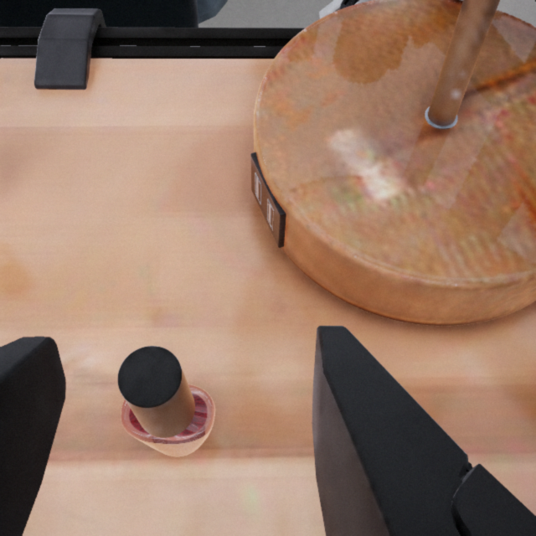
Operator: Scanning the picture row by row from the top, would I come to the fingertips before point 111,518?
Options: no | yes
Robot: yes
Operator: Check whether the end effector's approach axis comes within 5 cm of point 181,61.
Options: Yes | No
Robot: Yes
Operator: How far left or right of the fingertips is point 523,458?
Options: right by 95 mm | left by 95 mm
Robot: right by 95 mm
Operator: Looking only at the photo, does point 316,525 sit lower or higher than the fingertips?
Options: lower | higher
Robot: lower
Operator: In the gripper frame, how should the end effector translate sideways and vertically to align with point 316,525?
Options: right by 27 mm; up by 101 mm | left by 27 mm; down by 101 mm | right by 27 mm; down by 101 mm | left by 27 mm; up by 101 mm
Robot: right by 27 mm; down by 101 mm
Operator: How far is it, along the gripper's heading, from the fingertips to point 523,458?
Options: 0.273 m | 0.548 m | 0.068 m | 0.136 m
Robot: 0.068 m
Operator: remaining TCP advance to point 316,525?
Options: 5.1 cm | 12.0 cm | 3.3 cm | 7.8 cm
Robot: 5.1 cm
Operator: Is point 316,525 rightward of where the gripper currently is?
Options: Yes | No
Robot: Yes
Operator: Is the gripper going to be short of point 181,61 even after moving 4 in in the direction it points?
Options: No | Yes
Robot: Yes
